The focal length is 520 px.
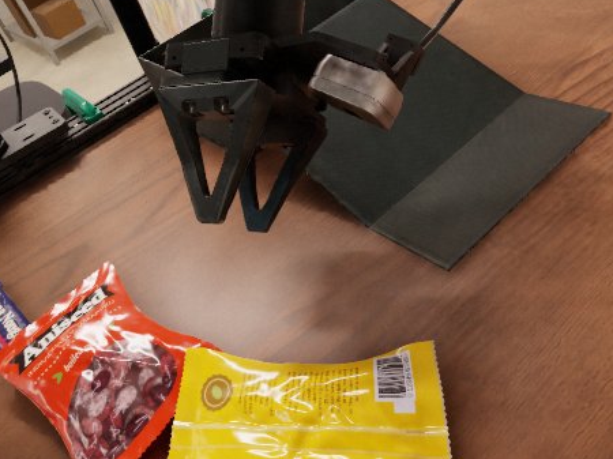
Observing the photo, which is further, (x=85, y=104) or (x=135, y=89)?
(x=135, y=89)

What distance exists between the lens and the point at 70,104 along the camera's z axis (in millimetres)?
647

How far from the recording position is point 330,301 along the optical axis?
36.6 cm

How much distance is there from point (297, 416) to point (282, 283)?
4.88 inches

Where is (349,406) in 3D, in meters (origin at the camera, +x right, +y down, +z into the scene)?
(0.022, 0.093, 0.278)

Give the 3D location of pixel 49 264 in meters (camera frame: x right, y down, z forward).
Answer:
(-0.243, 0.033, 0.473)

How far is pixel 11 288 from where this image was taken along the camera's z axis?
463 mm

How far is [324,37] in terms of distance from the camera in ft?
0.903

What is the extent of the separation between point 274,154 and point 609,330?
0.314 metres

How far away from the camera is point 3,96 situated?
1.566 meters

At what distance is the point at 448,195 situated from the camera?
0.408 meters

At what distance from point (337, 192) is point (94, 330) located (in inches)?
8.25

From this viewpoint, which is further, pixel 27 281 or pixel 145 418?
pixel 27 281

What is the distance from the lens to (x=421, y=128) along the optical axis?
1.477 feet

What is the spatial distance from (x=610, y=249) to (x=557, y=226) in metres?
0.035

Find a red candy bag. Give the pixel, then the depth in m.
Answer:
[101,337], 0.357 m

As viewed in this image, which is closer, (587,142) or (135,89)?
(587,142)

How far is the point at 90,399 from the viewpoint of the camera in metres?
0.328
